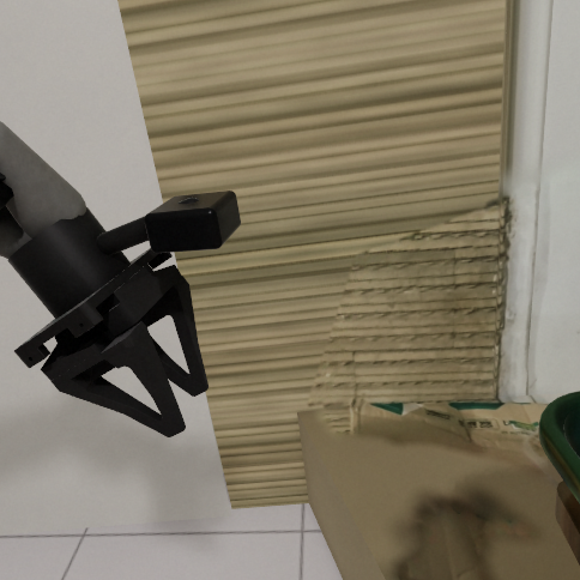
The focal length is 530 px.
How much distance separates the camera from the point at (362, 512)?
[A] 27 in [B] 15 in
A
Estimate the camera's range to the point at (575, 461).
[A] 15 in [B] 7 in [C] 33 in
A
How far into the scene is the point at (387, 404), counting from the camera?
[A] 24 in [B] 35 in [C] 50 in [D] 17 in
B
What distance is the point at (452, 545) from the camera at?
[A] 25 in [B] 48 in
A
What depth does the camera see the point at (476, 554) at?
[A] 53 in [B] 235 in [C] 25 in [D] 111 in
C
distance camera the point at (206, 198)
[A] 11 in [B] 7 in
A
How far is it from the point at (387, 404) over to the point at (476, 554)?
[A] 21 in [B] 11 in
B
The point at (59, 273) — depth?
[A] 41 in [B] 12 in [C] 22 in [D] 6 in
B
